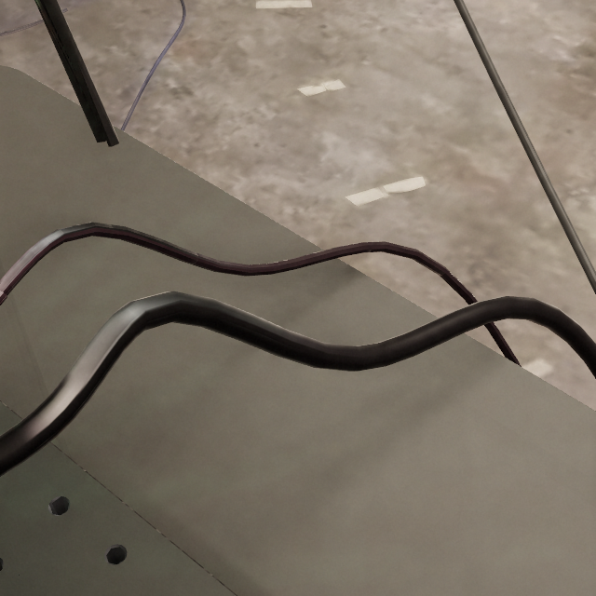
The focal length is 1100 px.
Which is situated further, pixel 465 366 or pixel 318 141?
pixel 318 141

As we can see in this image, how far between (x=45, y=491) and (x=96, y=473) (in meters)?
0.025

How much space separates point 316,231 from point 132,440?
1.278 metres

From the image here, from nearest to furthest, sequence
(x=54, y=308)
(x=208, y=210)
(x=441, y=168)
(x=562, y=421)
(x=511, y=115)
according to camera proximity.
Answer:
(x=562, y=421) → (x=54, y=308) → (x=208, y=210) → (x=511, y=115) → (x=441, y=168)

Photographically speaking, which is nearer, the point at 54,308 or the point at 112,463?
the point at 112,463

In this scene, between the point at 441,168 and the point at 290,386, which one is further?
the point at 441,168

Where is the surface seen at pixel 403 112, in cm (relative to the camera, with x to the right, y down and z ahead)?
(17.3, -30.4, 179.7)

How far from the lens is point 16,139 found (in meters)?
0.468

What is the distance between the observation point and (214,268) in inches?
13.96

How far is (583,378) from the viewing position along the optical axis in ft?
4.683

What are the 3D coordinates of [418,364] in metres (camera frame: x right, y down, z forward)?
(0.041, 0.023, 0.374)

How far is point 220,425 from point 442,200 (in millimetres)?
1330

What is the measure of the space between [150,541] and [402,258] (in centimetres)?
128.6

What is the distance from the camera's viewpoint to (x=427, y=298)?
5.023ft

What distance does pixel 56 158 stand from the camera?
1.503 feet

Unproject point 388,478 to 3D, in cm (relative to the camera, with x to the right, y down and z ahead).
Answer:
(2.9, 5.7, 34.5)

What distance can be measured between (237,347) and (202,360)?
13mm

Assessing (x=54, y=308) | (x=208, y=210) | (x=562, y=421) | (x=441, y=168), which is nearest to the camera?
(x=562, y=421)

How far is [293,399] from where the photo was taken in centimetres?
36.8

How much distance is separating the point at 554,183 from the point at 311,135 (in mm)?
393

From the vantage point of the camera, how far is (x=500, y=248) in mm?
1587

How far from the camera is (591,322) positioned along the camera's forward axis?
1488mm

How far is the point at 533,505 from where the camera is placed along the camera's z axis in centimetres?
33.5
